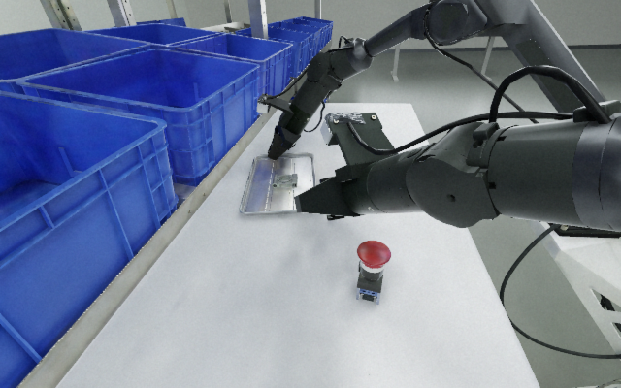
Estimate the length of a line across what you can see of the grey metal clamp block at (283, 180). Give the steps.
Actual span: about 5.2 cm
Edge pixels: (272, 180), (297, 180)
Span in pixels = 297 - 272 = 25 px
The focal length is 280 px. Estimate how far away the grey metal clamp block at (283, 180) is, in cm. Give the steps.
Depth = focal length * actual span / span in pixels = 280 * 5.2 / 25 = 58.2 cm
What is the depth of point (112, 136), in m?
0.45
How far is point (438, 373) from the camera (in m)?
0.29
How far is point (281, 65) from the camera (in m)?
1.08
